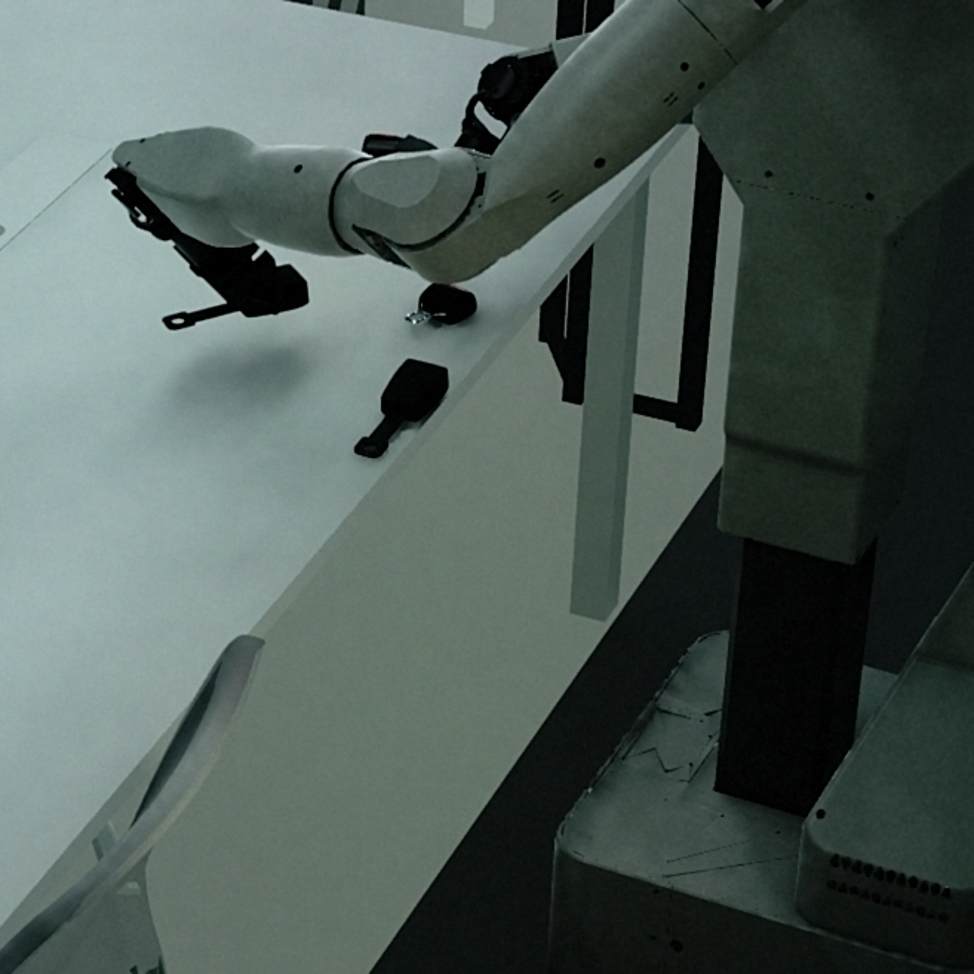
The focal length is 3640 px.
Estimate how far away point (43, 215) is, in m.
4.16
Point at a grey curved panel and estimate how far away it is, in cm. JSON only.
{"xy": [71, 968], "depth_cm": 321.4}
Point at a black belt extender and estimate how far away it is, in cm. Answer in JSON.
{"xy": [446, 309], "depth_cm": 392.8}
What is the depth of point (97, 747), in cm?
328.4
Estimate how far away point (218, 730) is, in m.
2.96
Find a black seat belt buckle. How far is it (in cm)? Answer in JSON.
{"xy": [401, 398], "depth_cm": 376.1}
